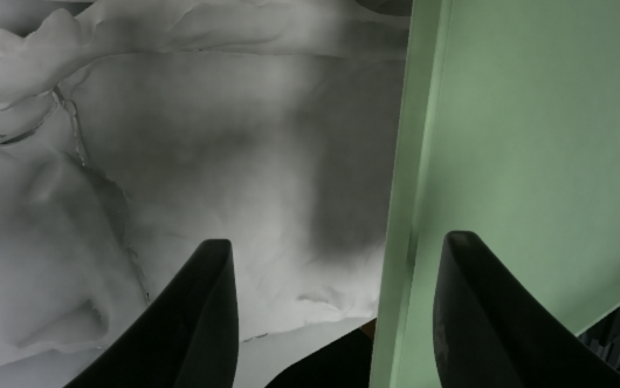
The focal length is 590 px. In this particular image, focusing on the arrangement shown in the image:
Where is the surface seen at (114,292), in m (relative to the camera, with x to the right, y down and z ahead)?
(-0.082, 0.041, 0.249)

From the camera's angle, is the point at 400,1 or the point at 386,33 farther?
the point at 400,1

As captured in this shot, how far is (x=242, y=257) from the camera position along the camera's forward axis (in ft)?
0.973

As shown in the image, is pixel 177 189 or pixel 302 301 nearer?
pixel 177 189

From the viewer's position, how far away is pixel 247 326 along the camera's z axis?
0.331 metres

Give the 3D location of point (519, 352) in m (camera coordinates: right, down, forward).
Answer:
(0.026, 0.019, 0.072)

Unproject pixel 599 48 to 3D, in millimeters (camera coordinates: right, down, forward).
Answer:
(106, -53, 214)

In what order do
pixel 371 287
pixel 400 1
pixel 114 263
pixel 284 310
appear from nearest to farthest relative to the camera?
pixel 114 263 < pixel 400 1 < pixel 284 310 < pixel 371 287

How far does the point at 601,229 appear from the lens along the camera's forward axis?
0.931 ft

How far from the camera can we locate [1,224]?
214mm

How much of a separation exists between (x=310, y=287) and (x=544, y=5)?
21.6 centimetres

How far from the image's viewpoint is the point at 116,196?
0.240m

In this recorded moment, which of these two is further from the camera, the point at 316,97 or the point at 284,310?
the point at 284,310

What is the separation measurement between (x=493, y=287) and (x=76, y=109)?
17.9 centimetres

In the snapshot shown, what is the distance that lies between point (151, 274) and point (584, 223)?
0.653ft

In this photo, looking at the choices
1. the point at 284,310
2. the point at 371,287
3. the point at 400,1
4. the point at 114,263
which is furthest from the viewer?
the point at 371,287

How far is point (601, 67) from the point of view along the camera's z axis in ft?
0.725

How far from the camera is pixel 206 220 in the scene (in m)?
0.273

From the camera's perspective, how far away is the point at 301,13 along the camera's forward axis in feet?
0.713

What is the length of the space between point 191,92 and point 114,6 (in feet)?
0.243

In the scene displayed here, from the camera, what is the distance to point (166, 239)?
0.884 feet

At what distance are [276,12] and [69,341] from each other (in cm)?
15.7

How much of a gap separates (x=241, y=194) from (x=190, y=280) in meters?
0.195
